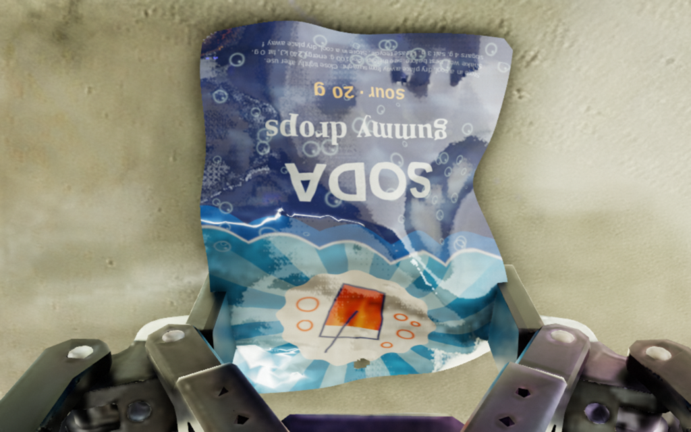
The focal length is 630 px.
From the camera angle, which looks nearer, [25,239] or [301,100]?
[301,100]

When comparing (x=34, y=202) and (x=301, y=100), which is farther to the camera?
(x=34, y=202)

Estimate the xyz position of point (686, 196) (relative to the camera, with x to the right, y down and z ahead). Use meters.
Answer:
(0.105, -0.006, 0.194)

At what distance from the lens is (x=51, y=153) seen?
17.2 cm

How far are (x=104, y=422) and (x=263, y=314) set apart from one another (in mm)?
48

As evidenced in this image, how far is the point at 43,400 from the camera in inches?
4.58

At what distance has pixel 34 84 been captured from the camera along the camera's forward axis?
0.164m

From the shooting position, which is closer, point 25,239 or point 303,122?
point 303,122

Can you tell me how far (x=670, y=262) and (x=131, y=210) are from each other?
0.170m

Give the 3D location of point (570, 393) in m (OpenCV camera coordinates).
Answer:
(0.044, 0.034, 0.122)

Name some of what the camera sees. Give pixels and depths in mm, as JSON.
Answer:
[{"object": "blue packet", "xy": [331, 150], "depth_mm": 147}]

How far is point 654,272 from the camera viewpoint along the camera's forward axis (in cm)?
20.6

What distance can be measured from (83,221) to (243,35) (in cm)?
7.7

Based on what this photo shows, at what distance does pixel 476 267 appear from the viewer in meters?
0.166

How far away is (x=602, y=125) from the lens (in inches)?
7.12

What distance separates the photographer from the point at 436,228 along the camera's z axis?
0.533ft

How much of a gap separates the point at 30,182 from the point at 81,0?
0.176 ft

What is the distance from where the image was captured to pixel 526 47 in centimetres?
16.9
